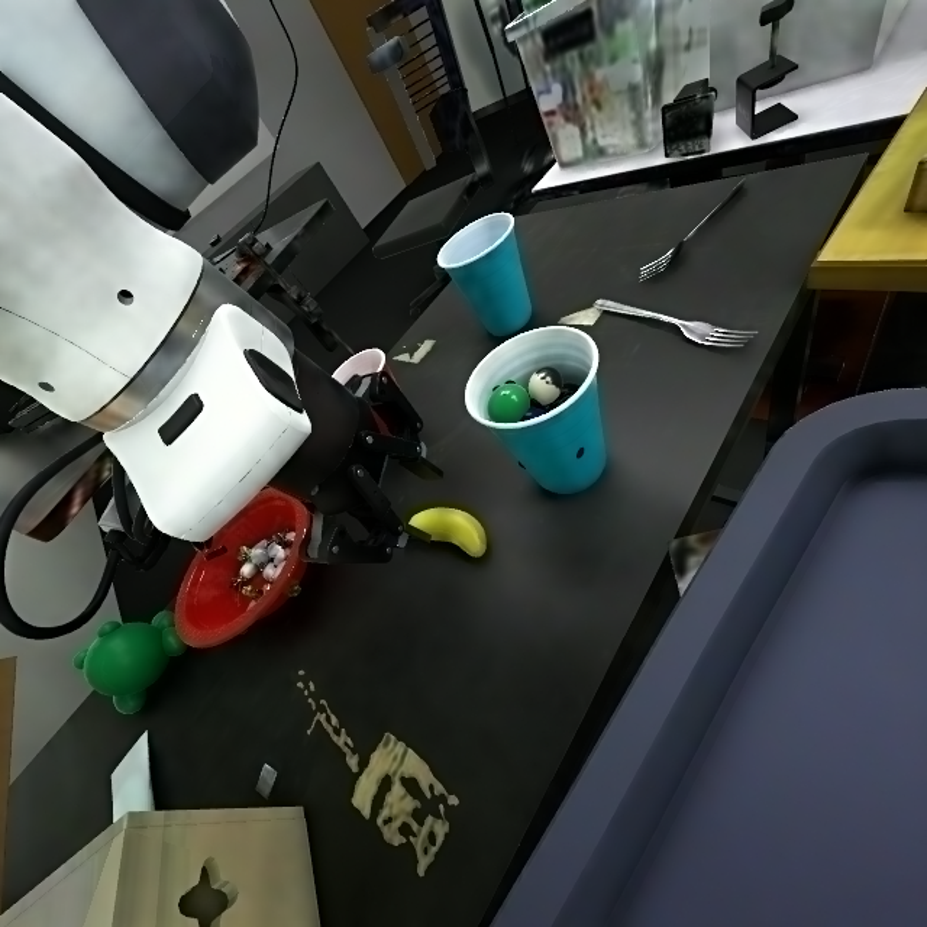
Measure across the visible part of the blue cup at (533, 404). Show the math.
Physical size ≈ 12.1 cm
Edges: (528, 331), (539, 483)
Size in the image = √((539 − 528)² + (483 − 331)²) = 152 px
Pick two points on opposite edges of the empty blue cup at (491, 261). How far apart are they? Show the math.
Physical size ≈ 13.2 cm
Edges: (466, 227), (531, 315)
Size in the image = √((531 − 466)² + (315 − 227)²) = 109 px
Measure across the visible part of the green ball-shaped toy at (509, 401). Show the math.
Physical size ≈ 3.1 cm
Edges: (488, 401), (529, 401)
Size in the image = 529 − 488 = 41 px
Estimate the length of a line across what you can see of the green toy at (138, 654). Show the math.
Physical size ≈ 8.0 cm
Edges: (101, 624), (161, 674)
Size in the image = √((161 − 101)² + (674 − 624)²) = 78 px
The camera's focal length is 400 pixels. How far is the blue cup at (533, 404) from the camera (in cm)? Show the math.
Depth = focal length × physical size ÷ size in the image = 400 × 12.1 ÷ 152 = 31.8 cm
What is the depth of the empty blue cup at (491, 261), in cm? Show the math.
Depth = focal length × physical size ÷ size in the image = 400 × 13.2 ÷ 109 = 48.4 cm
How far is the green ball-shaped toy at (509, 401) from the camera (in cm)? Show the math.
Depth = focal length × physical size ÷ size in the image = 400 × 3.1 ÷ 41 = 30.2 cm
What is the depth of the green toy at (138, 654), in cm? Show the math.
Depth = focal length × physical size ÷ size in the image = 400 × 8.0 ÷ 78 = 41.0 cm
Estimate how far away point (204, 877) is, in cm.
23.1
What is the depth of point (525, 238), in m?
0.664
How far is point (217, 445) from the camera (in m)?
0.140
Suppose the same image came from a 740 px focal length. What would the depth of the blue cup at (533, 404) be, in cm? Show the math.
Depth = focal length × physical size ÷ size in the image = 740 × 12.1 ÷ 152 = 58.9 cm
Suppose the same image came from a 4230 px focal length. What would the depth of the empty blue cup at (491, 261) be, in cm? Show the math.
Depth = focal length × physical size ÷ size in the image = 4230 × 13.2 ÷ 109 = 512.3 cm
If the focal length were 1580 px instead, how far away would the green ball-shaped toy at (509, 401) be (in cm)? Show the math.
Depth = focal length × physical size ÷ size in the image = 1580 × 3.1 ÷ 41 = 119.5 cm
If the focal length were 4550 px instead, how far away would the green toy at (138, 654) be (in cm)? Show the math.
Depth = focal length × physical size ÷ size in the image = 4550 × 8.0 ÷ 78 = 466.7 cm
